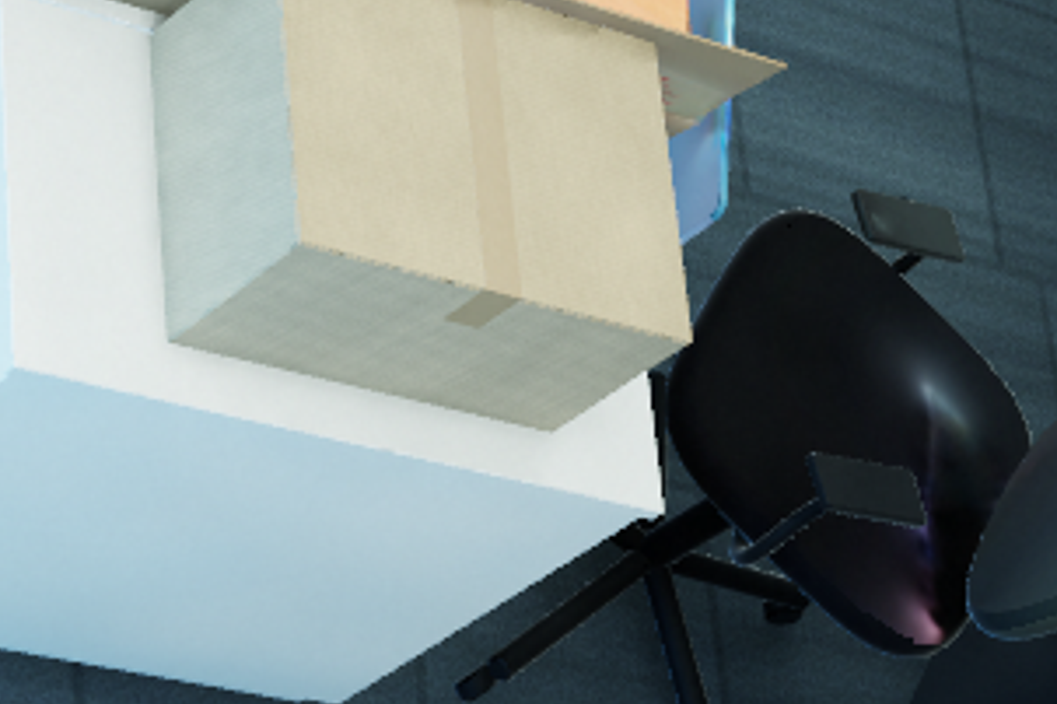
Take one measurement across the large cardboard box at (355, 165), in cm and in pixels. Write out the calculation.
Real span ≈ 56.9 cm
Edge pixels: (154, 118), (678, 242)
Span in the image = sqrt((678 - 154)^2 + (242 - 118)^2) = 538 px
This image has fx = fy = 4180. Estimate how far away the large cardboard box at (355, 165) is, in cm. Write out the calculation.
Depth = focal length * real span / span in the image = 4180 * 56.9 / 538 = 442.1 cm
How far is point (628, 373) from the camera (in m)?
4.470
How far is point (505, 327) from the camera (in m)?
4.343
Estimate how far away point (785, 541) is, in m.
4.876
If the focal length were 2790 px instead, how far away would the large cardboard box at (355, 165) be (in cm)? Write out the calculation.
Depth = focal length * real span / span in the image = 2790 * 56.9 / 538 = 295.1 cm
